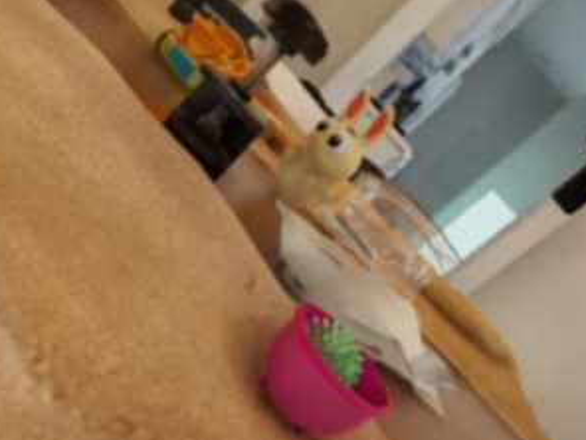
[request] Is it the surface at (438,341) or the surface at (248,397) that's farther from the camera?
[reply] surface at (438,341)
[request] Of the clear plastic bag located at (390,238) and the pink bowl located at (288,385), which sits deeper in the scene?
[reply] clear plastic bag
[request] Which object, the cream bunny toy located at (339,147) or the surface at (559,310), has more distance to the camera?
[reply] surface at (559,310)
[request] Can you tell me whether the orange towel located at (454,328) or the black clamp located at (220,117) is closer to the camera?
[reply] black clamp
